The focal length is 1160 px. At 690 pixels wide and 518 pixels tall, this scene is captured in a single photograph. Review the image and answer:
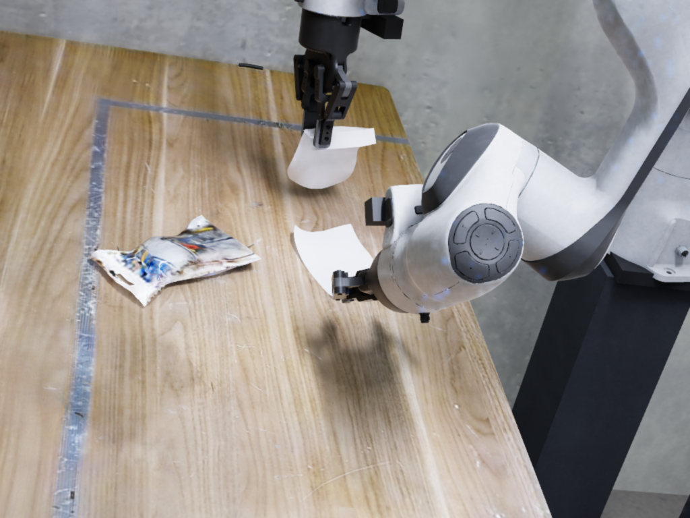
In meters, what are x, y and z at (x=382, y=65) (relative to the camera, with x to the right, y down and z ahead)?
(0.065, -0.337, 2.018)

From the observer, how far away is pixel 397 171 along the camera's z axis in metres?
1.754

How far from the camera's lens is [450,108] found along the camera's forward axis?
2077mm

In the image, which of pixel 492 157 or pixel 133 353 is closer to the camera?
pixel 492 157

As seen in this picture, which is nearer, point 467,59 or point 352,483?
point 352,483

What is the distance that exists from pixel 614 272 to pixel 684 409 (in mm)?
1017

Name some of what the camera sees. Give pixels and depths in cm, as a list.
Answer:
- white rectangular sheet [316,169]: 157.0 cm

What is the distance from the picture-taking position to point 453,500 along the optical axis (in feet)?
3.739

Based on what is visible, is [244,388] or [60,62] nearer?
[244,388]

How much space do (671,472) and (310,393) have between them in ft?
5.262

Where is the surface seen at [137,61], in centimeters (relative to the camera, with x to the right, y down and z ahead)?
(-34.1, -32.4, 190.8)

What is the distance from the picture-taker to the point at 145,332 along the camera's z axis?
1271mm

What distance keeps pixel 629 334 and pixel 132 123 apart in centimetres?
78.5

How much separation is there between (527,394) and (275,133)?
1.877 feet

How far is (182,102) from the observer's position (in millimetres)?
1806

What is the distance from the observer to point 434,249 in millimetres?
1033

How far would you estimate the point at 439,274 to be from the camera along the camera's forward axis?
1040 millimetres

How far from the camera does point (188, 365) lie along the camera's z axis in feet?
4.059
